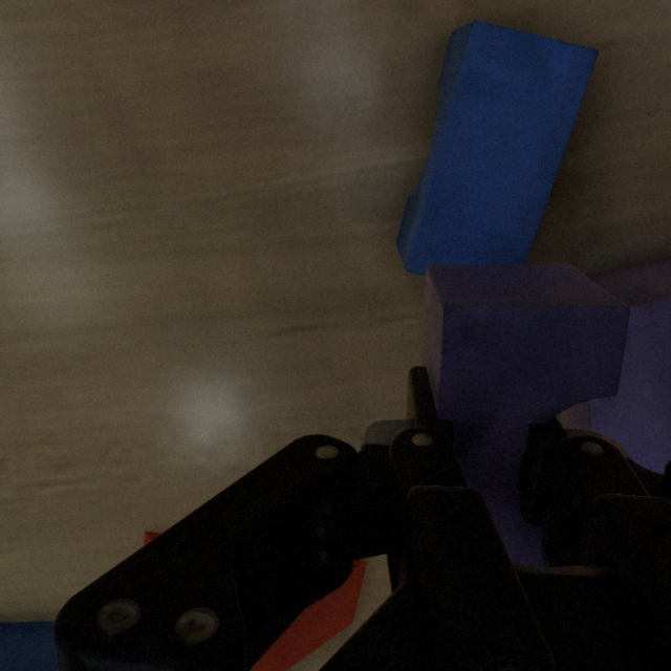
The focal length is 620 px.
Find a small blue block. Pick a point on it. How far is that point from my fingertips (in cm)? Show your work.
Where the fingertips would meet: at (463, 404), depth ≈ 16.4 cm
Small blue block: at (498, 104), depth ≈ 18.1 cm
Ahead = object depth - fingertip depth = 18.1 - 16.4 = 1.7 cm
Right of the fingertips ≈ 1.4 cm
Down from the fingertips ≈ -8.6 cm
Straight-line distance = √(ahead² + right² + down²) = √(1.7² + 1.4² + (-8.6)²) = 8.9 cm
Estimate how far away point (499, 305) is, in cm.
12.5
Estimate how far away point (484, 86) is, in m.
0.180
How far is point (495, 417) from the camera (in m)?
0.132
